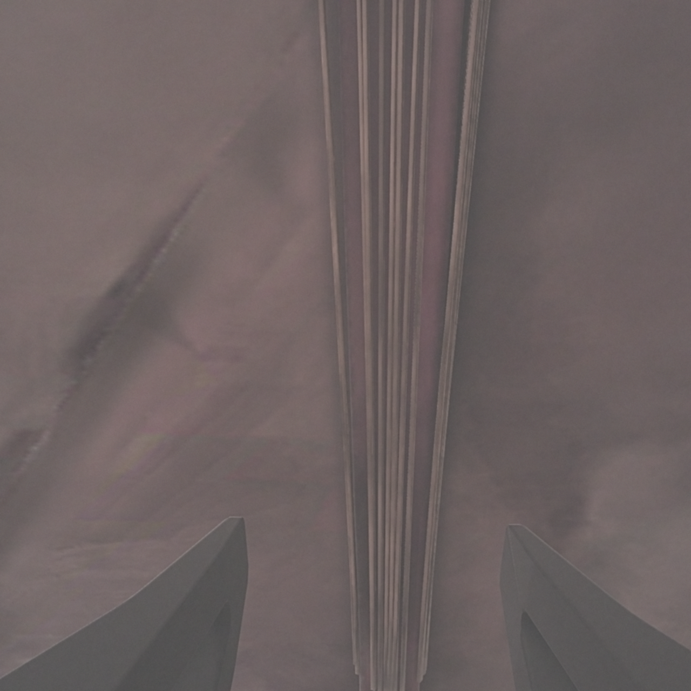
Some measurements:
Operator: Compute the depth of the spot at pixel [381, 527] in camera coordinates. In cm, please. Answer in JSON.
Robot: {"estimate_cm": 19.8}
Operator: Let me know the depth of the spot at pixel [437, 378]. In cm, please. Answer in JSON.
Robot: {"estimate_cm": 17.9}
Operator: how far away is the long dark grooved strip located at [393, 612] from the spot at pixel [381, 527]
In cm, please. Answer in JSON.
Robot: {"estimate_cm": 3.9}
Operator: Compared to the spot at pixel [384, 83], how much farther from the lens is the spot at pixel [427, 404] (cm)? Answer in JSON.
Robot: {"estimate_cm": 4.1}
